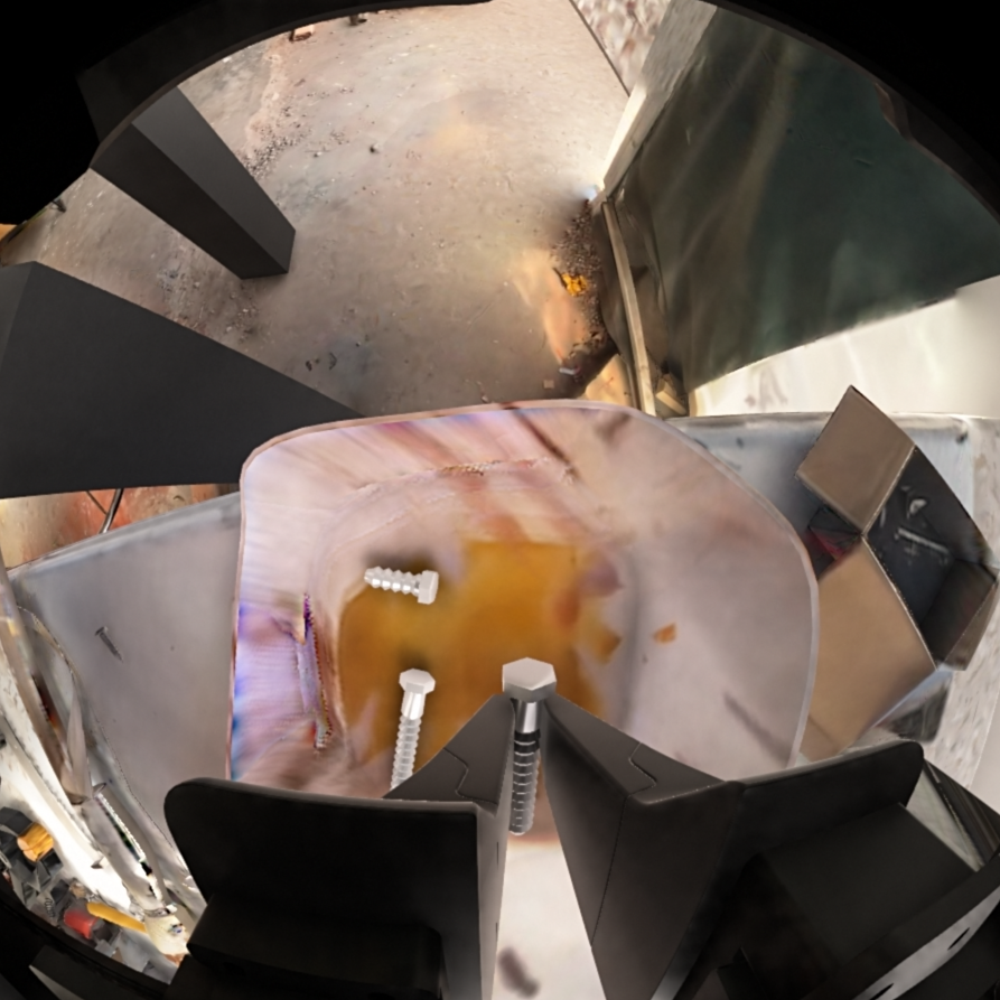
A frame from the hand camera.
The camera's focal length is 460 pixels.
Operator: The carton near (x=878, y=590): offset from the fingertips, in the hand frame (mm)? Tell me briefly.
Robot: That's 131 mm to the right, 22 mm up and 20 mm forward.
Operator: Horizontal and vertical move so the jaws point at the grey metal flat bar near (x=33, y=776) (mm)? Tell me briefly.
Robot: Shift 311 mm to the left and 110 mm down.
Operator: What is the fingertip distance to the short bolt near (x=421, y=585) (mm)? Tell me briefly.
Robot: Around 53 mm, I'd say.
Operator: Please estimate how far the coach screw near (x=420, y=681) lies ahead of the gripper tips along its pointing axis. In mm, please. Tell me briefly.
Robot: 41 mm forward.
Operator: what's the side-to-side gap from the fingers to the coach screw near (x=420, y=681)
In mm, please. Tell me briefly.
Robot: About 29 mm to the left.
